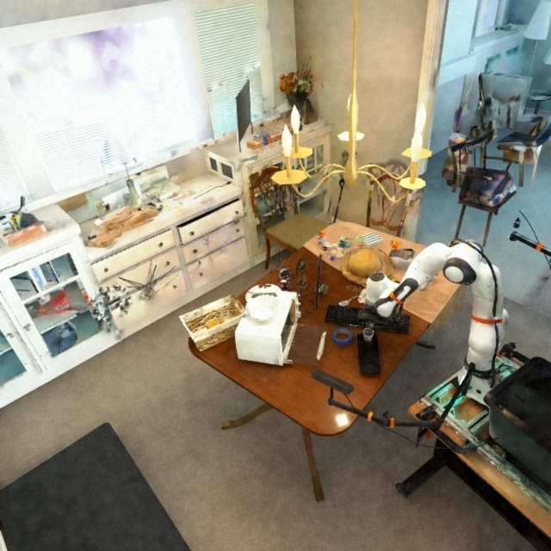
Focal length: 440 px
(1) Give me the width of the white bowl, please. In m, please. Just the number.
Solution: 0.16
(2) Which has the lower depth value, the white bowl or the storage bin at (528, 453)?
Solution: storage bin
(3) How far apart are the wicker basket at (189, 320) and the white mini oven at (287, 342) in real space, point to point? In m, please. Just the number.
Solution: 0.54
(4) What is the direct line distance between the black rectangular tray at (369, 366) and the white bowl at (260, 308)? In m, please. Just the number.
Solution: 0.60
